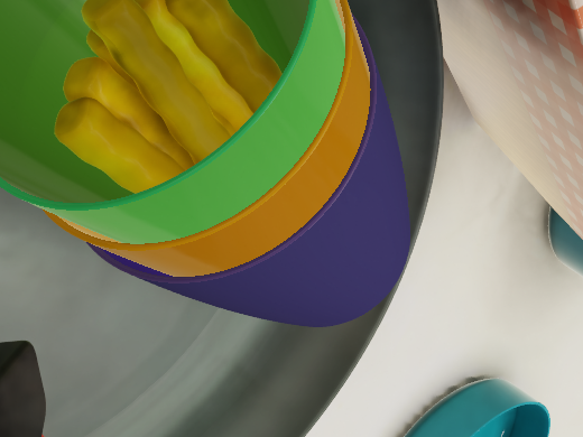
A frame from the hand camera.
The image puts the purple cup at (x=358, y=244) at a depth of 195 millimeters.
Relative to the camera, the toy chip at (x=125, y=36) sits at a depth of 186 millimeters.
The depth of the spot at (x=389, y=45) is 247 millimeters.
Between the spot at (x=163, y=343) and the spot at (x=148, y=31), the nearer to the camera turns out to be the spot at (x=148, y=31).
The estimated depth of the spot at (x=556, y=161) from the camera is 255 millimeters.
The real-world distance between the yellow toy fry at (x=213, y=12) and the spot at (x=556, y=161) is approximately 117 millimeters.
